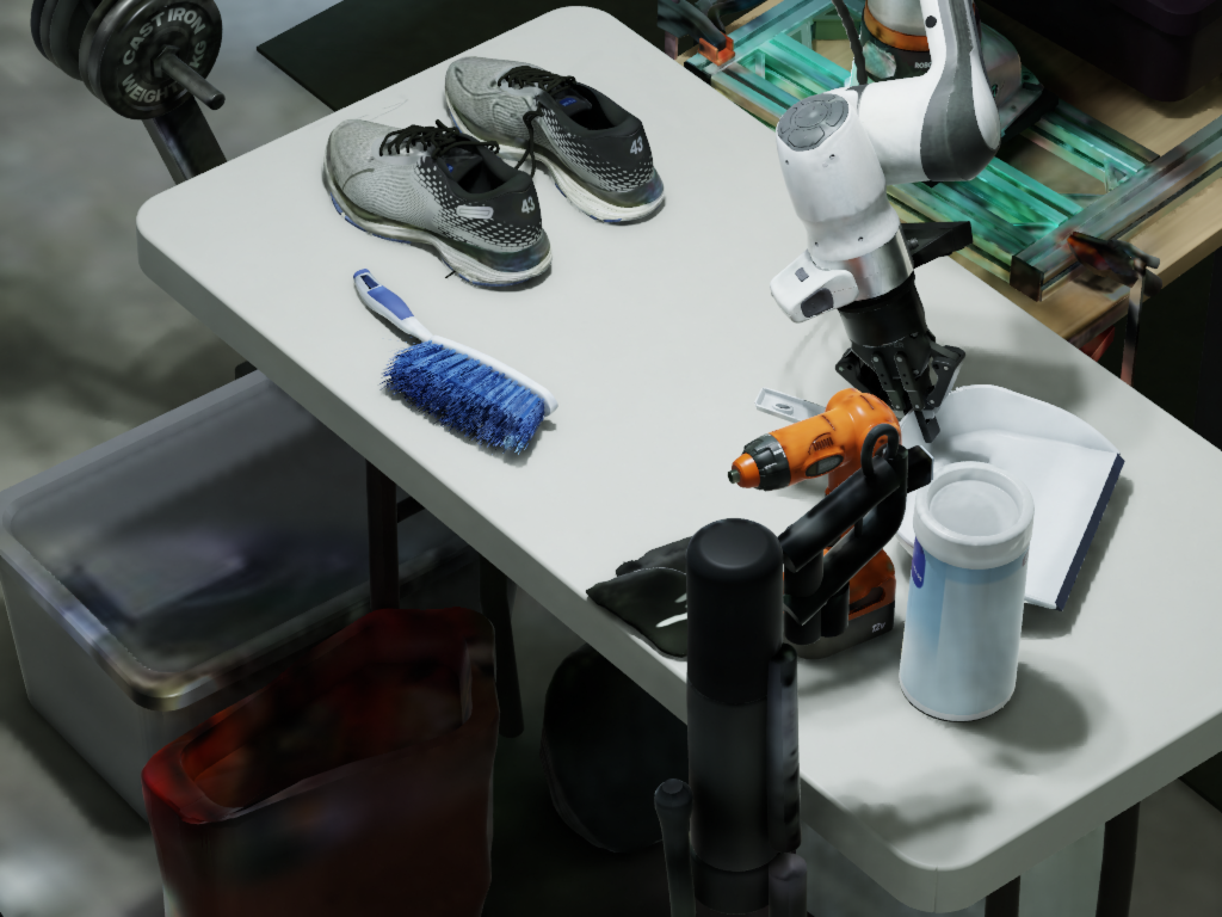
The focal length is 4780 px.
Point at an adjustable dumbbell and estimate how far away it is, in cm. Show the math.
Location: (137, 71)
Opposite edges: (49, 59), (215, 59)
Size in pixels = 215 - 49 = 166 px
True size ≈ 18.0 cm
Depth = focal length * true size / size in pixels = 4780 * 18.0 / 166 = 518.3 cm
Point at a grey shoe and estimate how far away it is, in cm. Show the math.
Location: (402, 202)
Opposite edges: (419, 242), (470, 136)
Size in pixels = sqrt((470 - 419)^2 + (242 - 136)^2) = 118 px
True size ≈ 11.8 cm
Depth = focal length * true size / size in pixels = 4780 * 11.8 / 118 = 478.0 cm
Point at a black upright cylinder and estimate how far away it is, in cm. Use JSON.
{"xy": [747, 869], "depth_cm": 419.0}
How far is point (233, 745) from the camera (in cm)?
510.7
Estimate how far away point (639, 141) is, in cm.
477.7
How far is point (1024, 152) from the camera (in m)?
5.14
